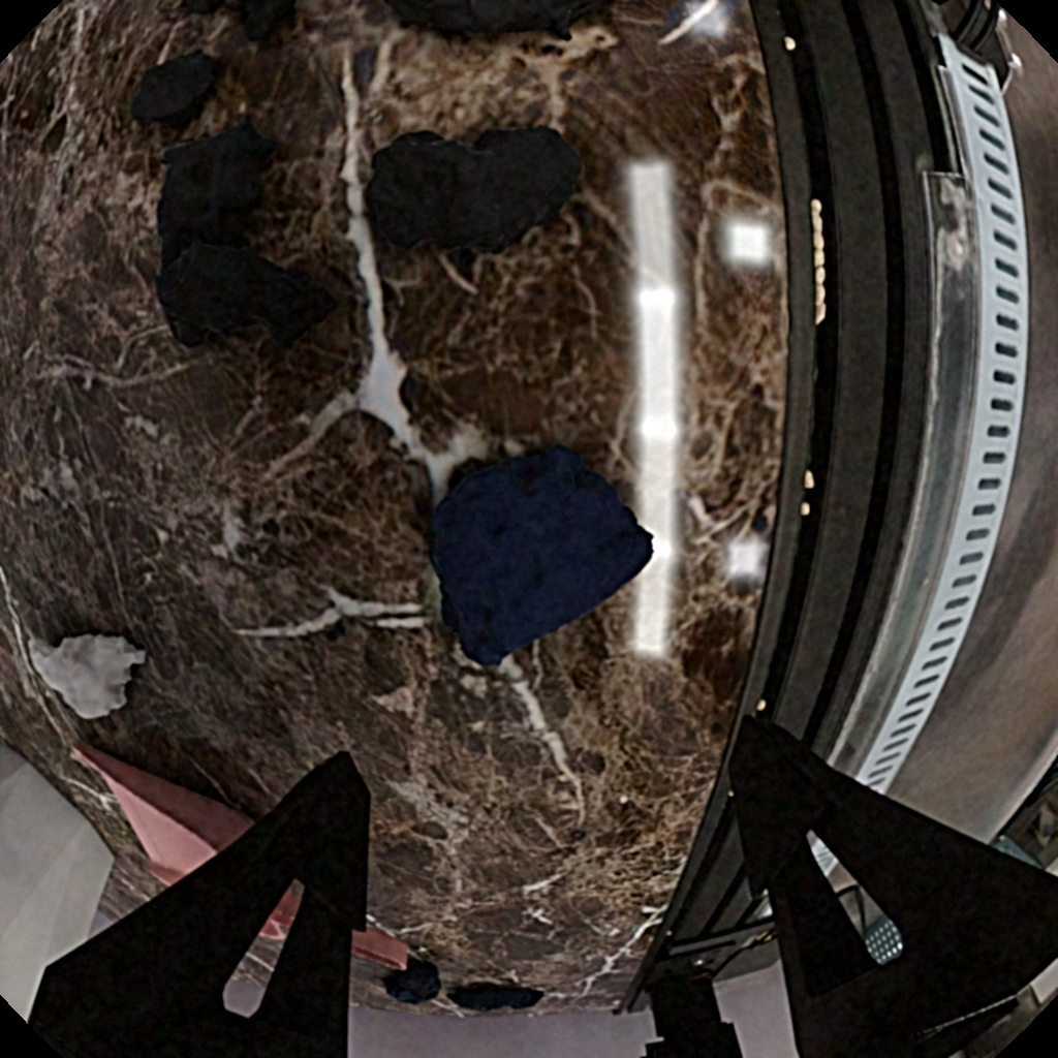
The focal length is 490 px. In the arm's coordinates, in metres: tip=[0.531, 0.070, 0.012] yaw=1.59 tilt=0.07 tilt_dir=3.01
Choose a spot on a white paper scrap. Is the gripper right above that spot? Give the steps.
White paper scrap: pixel (70, 670)
Spot straight below the gripper: (532, 617)
Offset right in the image ≈ -0.190 m
Offset up in the image ≈ -0.006 m
Image right, in the arm's axes = (cos(yaw), sin(yaw)) = (cos(1.59), sin(1.59)) = (-0.019, 1.000)
Image up, in the arm's axes = (-sin(yaw), cos(yaw)) = (-1.000, -0.019)
Move = offset right × image right + offset up × image up = -0.190 × (-0.019, 1.000) + (-0.006) × (-1.000, -0.019) = (0.010, -0.190) m
New position = tip + move = (0.531, 0.070) + (0.010, -0.190) = (0.541, -0.120) m
Distance to move = √(0.010² + (-0.190)²) = 0.190 m
Lined up (within 0.02 m)? 0.190 ≥ 0.02, so no
